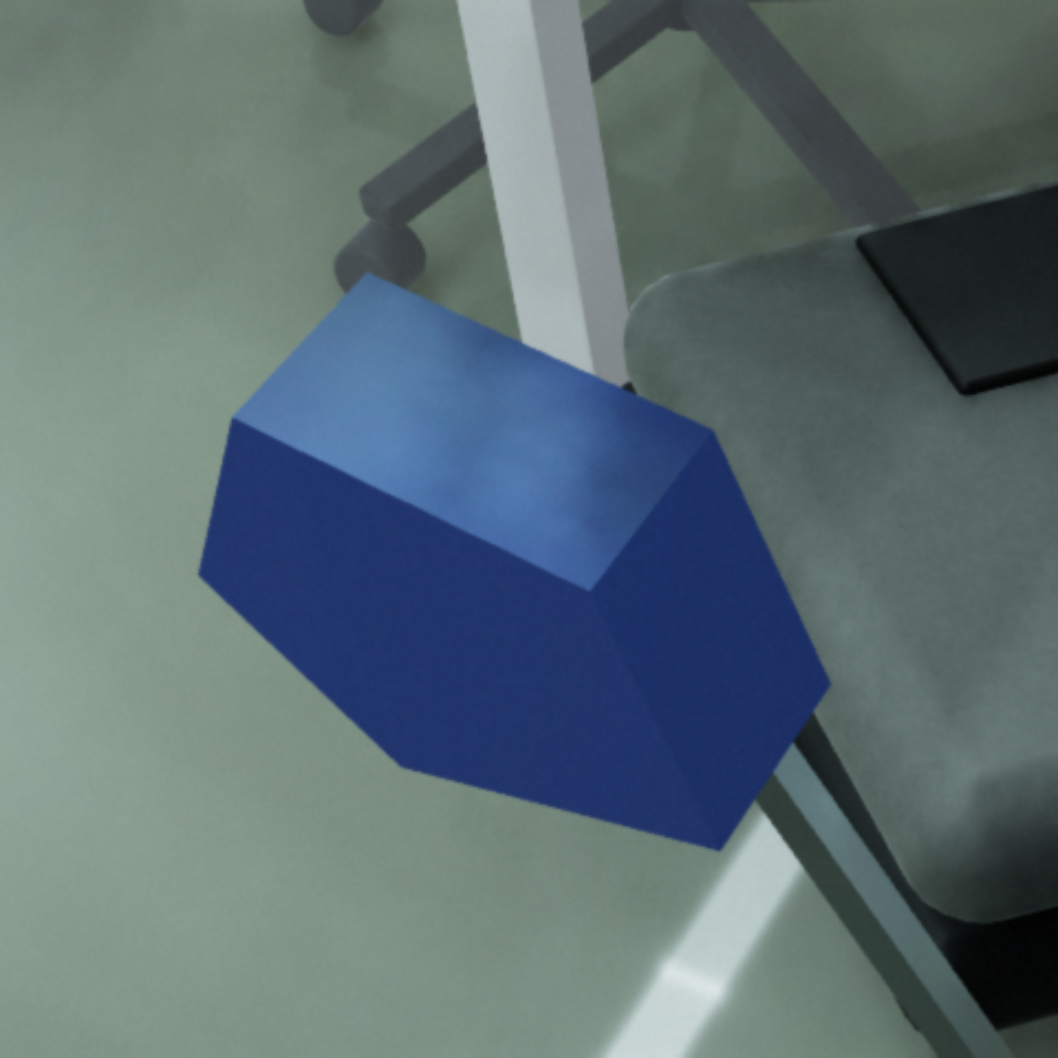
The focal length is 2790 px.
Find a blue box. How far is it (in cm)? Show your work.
Pixel: (525, 638)
Endpoints: (225, 446), (811, 714)
Size in pixels = sqrt((811 - 225)**2 + (714 - 446)**2) = 644 px
Actual size ~ 15.4 cm
Depth = focal length * actual size / size in pixels = 2790 * 15.4 / 644 = 66.7 cm
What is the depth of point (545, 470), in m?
0.64
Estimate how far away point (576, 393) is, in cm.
65.2
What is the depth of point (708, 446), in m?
0.64
